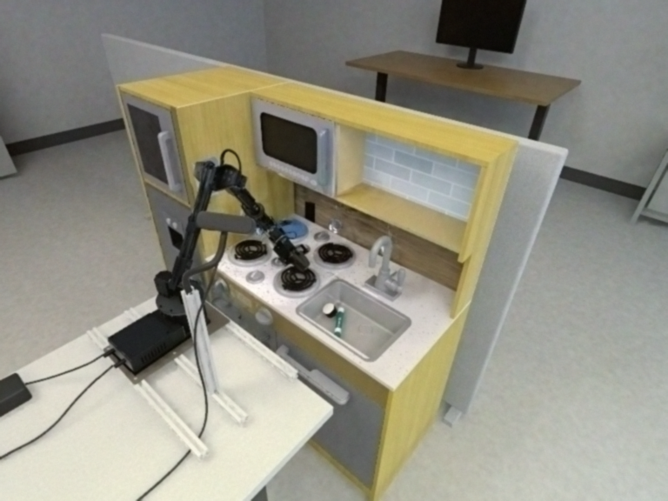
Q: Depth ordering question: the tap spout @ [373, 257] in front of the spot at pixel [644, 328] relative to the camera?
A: Yep.
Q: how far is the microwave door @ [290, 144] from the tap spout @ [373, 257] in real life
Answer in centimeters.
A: 39.4
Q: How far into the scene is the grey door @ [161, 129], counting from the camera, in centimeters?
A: 106.1
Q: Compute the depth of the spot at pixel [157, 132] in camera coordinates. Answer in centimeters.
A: 108.1
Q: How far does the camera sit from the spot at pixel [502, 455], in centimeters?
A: 138.0
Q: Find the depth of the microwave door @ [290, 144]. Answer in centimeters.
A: 111.0
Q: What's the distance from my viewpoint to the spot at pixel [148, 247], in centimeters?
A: 230.1
